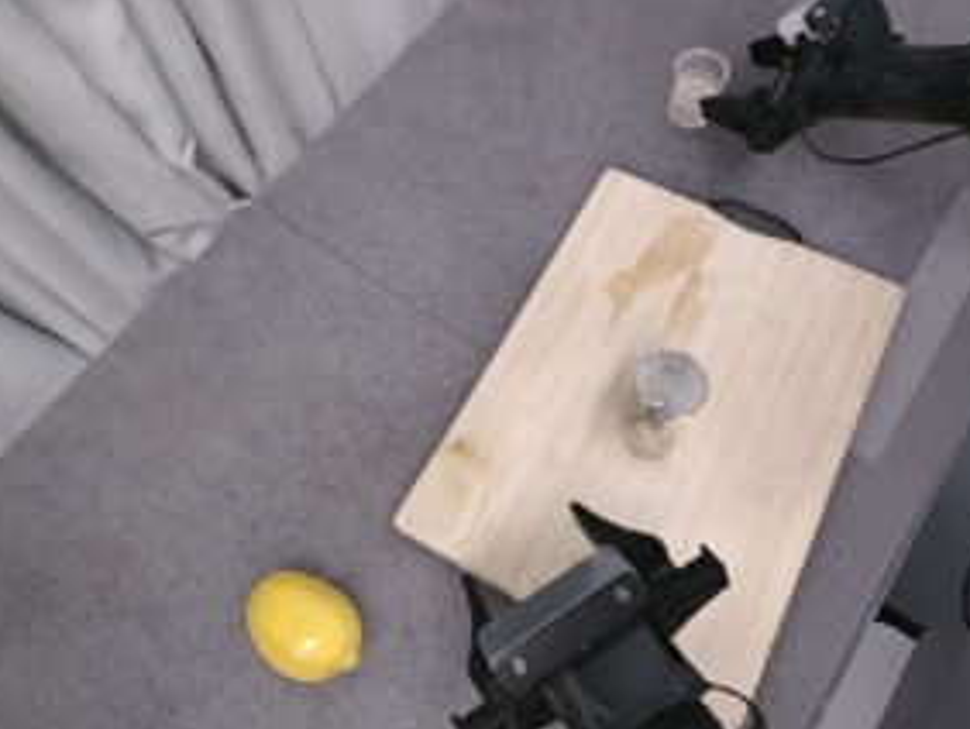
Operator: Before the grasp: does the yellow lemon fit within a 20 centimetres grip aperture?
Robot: Yes
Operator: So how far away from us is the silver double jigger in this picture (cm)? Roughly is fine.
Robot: About 55 centimetres from the camera.
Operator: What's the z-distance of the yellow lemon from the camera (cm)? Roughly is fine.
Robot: Close to 52 centimetres.
